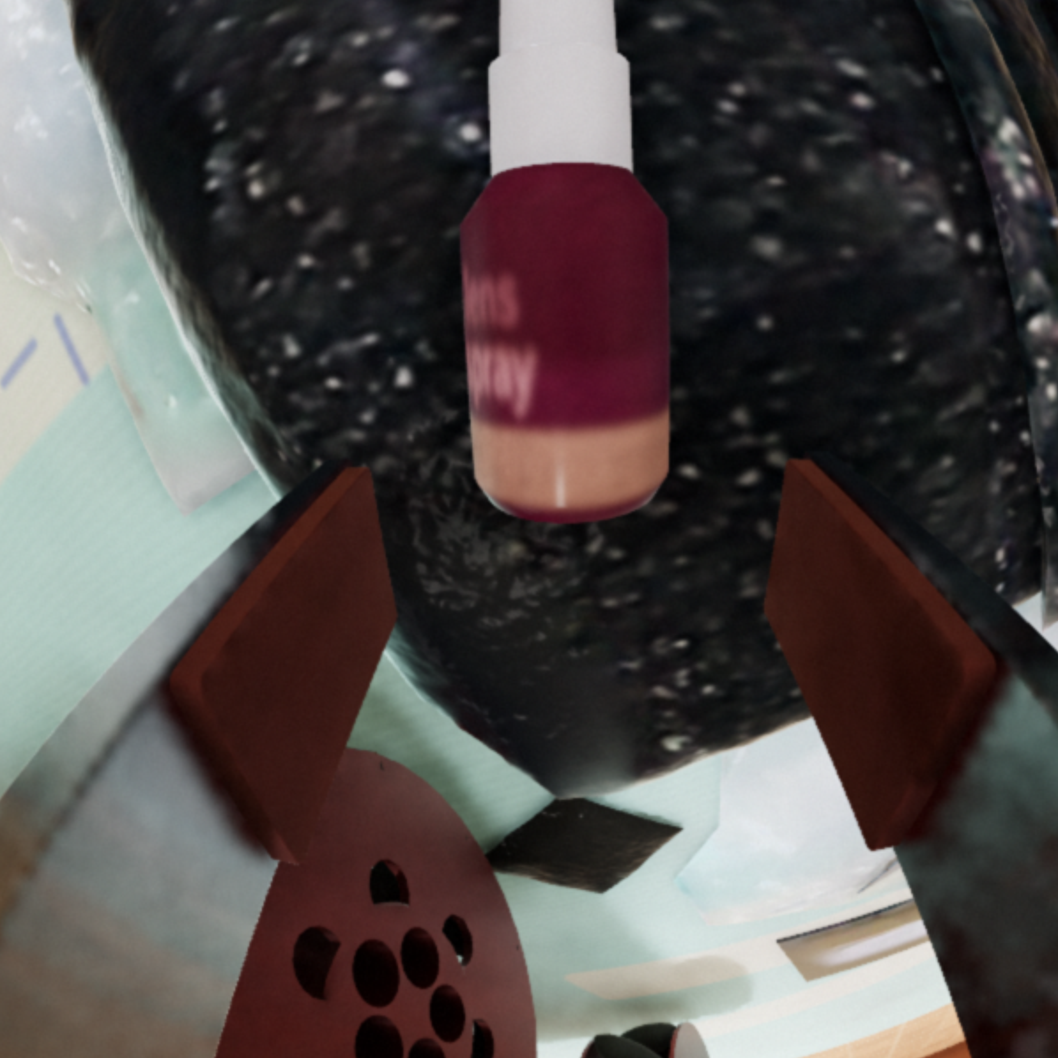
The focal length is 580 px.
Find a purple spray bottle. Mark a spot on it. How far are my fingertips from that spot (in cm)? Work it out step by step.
Where the fingertips would meet: pixel (579, 542), depth ≈ 7.5 cm
Purple spray bottle: pixel (552, 420), depth ≈ 7.3 cm
Forward = object depth − fingertip depth = 7.3 − 7.5 = -0.2 cm
Right of the fingertips ≈ -0.3 cm
Down from the fingertips ≈ -1.6 cm
Total distance = √(forward² + right² + down²) = √((-0.2)² + (-0.3)² + (-1.6)²) = 1.6 cm
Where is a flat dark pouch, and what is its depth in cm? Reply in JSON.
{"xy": [565, 848], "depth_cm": 23.7}
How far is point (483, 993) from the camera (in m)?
0.155
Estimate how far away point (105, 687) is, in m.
0.030
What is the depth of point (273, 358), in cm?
9.7
